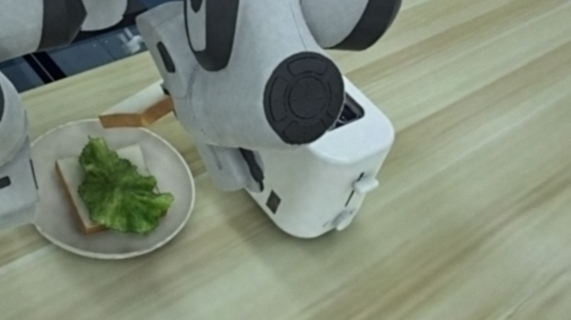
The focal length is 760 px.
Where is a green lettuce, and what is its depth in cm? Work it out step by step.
Position in the image: (111, 186)
Edge pixels: (80, 166), (158, 225)
Apparent span = sqrt((158 - 80)^2 + (225 - 166)^2) = 98 px
Physical span ≈ 12.0 cm
Depth = focal length * physical span / apparent span = 760 * 12.0 / 98 = 93.1 cm
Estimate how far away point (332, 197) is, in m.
0.908
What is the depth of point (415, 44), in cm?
134.5
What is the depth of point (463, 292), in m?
0.966
